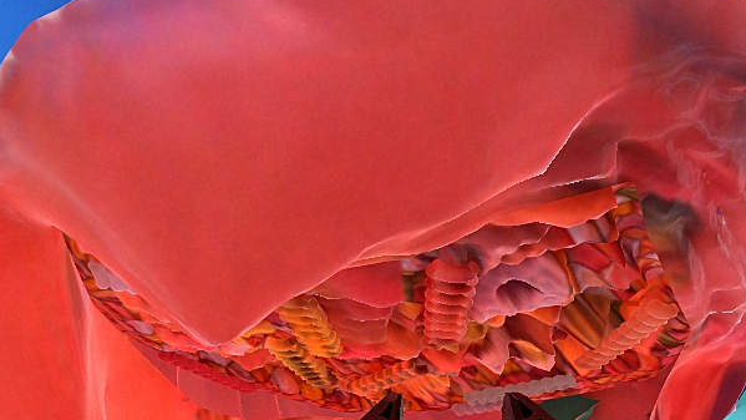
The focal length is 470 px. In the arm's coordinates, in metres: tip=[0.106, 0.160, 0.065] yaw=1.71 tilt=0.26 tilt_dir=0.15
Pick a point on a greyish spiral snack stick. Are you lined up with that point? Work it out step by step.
Greyish spiral snack stick: pixel (531, 389)
Spot straight below the gripper: (450, 298)
Error right in the image ≈ 0.044 m
Error up in the image ≈ -0.097 m
Image right, in the arm's axes = (cos(yaw), sin(yaw)) = (cos(1.71), sin(1.71)) = (-0.139, 0.990)
Image up, in the arm's axes = (-sin(yaw), cos(yaw)) = (-0.990, -0.139)
Move = error right × image right + error up × image up = 0.044 × (-0.139, 0.990) + (-0.097) × (-0.990, -0.139) = (0.090, 0.057) m
Goal = tip + move = (0.106, 0.160) + (0.090, 0.057) = (0.196, 0.217) m
Distance to move = √(0.090² + 0.057²) = 0.107 m
Lined up (within 0.02 m)? 0.107 ≥ 0.02, so no
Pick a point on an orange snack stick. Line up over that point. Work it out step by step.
Orange snack stick: pixel (613, 343)
Spot straight below the gripper: (450, 298)
Error right in the image ≈ 0.064 m
Error up in the image ≈ -0.040 m
Image right, in the arm's axes = (cos(yaw), sin(yaw)) = (cos(1.71), sin(1.71)) = (-0.139, 0.990)
Image up, in the arm's axes = (-sin(yaw), cos(yaw)) = (-0.990, -0.139)
Move = error right × image right + error up × image up = 0.064 × (-0.139, 0.990) + (-0.040) × (-0.990, -0.139) = (0.031, 0.069) m
Goal = tip + move = (0.106, 0.160) + (0.031, 0.069) = (0.137, 0.229) m
Distance to move = √(0.031² + 0.069²) = 0.076 m
Lined up before the move (within 0.02 m)? 0.076 ≥ 0.02, so no
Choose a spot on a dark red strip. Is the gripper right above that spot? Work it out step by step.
Dark red strip: pixel (162, 355)
Spot straight below the gripper: (450, 298)
Error right in the image ≈ -0.126 m
Error up in the image ≈ -0.070 m
Image right, in the arm's axes = (cos(yaw), sin(yaw)) = (cos(1.71), sin(1.71)) = (-0.139, 0.990)
Image up, in the arm's axes = (-sin(yaw), cos(yaw)) = (-0.990, -0.139)
Move = error right × image right + error up × image up = -0.126 × (-0.139, 0.990) + (-0.070) × (-0.990, -0.139) = (0.087, -0.115) m
Goal = tip + move = (0.106, 0.160) + (0.087, -0.115) = (0.193, 0.045) m
Distance to move = √(0.087² + (-0.115)²) = 0.144 m
Lined up (within 0.02 m)? 0.144 ≥ 0.02, so no
